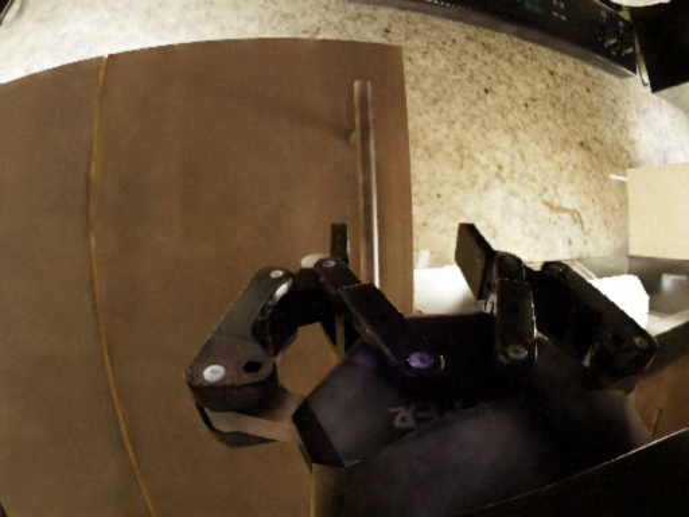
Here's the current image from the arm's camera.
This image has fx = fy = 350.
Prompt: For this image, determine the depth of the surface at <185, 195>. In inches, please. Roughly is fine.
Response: 9in

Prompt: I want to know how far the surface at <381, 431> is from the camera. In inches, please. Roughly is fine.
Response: 3in

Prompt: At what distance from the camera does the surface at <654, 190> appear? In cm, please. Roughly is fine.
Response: 62cm

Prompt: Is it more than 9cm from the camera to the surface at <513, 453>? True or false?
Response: false

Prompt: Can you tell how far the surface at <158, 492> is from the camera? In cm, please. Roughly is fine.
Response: 24cm

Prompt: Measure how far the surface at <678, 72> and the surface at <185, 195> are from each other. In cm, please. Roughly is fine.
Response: 116cm

